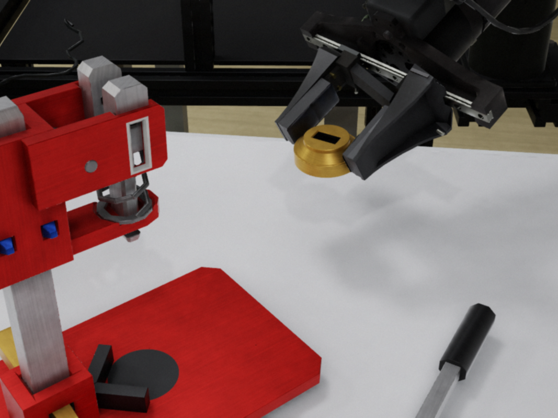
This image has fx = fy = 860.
Find the depth of the spring seen at (x=145, y=211). Measure in centimeters. Return JSON. -> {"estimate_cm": 41.3}
Point (x=101, y=18) to the spring seen at (x=145, y=211), how far? Measure in centimeters. Return JSON. -> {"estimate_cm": 66.0}
Does the camera see point (x=164, y=307) at a greater distance than point (x=548, y=30)? Return JSON. -> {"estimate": false}
Looking at this photo, what's the depth of the lever seen at (x=457, y=363)? Measure in centimeters. Return JSON. -> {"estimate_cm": 48.5}
Which is the more distant of the bell seen at (x=311, y=155) and point (x=101, y=18)? Return JSON. -> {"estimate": "point (x=101, y=18)"}
Say how far the lever seen at (x=457, y=363) is from the bell seen at (x=311, y=155). Measure in centimeters. Return JSON. -> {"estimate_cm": 15.7}
